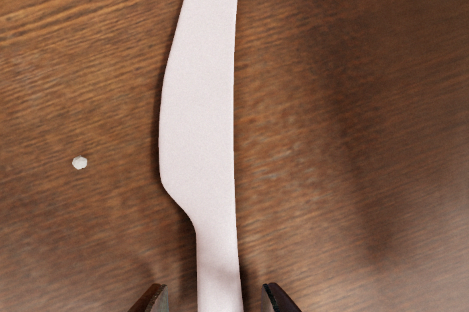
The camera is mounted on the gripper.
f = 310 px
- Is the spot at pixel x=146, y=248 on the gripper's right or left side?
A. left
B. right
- A.
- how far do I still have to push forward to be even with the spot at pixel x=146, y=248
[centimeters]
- 0.6 cm.
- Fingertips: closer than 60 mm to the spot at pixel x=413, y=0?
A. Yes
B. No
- B.
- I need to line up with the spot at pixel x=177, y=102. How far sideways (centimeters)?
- Left 1.1 cm.
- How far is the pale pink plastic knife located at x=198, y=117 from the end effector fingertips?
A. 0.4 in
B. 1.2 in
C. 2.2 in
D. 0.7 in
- C.
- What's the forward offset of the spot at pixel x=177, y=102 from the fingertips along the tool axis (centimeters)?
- 1.4 cm.
